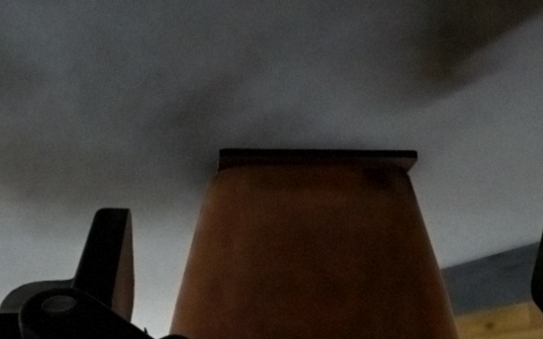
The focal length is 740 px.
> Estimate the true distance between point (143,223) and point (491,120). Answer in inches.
~5.1 in
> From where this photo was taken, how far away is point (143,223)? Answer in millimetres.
~267 mm
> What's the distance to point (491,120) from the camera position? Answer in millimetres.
~188 mm
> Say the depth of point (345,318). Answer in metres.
~0.182 m
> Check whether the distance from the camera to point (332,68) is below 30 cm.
yes
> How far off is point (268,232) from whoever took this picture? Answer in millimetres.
~194 mm
